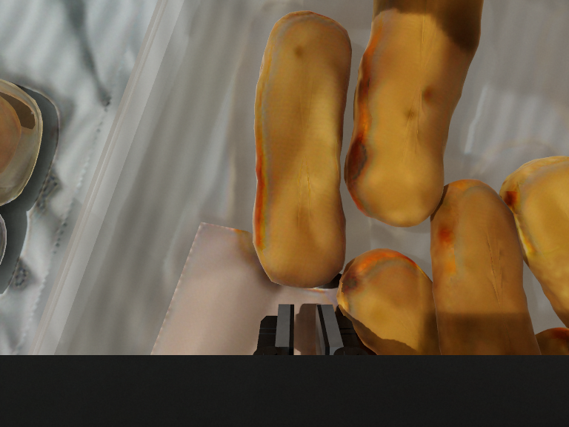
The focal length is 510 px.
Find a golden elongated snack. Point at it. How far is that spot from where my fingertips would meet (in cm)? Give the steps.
Where the fingertips would meet: pixel (305, 332), depth ≈ 21.2 cm
Golden elongated snack: pixel (313, 140), depth ≈ 20.9 cm
Forward = object depth − fingertip depth = 20.9 − 21.2 = -0.3 cm
Right of the fingertips ≈ 0.3 cm
Down from the fingertips ≈ -8.0 cm
Total distance = √(forward² + right² + down²) = √((-0.3)² + 0.3² + (-8.0)²) = 8.0 cm
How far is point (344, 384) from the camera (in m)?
0.049
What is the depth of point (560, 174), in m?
0.220
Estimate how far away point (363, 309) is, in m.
0.212
